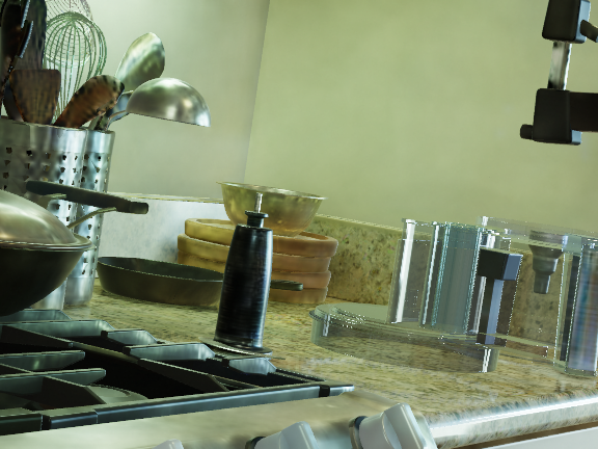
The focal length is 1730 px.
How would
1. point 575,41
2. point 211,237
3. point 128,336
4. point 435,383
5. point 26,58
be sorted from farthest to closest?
point 211,237
point 26,58
point 435,383
point 128,336
point 575,41

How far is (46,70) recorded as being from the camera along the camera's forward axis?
1675 mm

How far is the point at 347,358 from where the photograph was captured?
167.5 cm

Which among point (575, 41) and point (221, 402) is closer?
point (575, 41)

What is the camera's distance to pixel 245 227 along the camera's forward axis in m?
1.56

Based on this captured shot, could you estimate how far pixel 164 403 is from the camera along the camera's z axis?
1141 mm

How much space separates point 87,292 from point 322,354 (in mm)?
265

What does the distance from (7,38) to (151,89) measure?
21.8 centimetres

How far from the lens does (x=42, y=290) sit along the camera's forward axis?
1.33 metres

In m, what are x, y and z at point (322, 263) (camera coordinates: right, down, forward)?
(0.028, 0.047, 2.104)

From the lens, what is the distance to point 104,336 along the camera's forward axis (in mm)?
1373

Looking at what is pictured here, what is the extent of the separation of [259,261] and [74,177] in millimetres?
210

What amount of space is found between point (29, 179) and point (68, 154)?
4.6cm

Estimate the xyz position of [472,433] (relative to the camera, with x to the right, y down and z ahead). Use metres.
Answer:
(0.147, 0.177, 1.471)

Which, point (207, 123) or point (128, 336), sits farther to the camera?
point (207, 123)

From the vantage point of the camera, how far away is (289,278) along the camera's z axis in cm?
207.0

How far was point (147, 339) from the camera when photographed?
142.0 cm
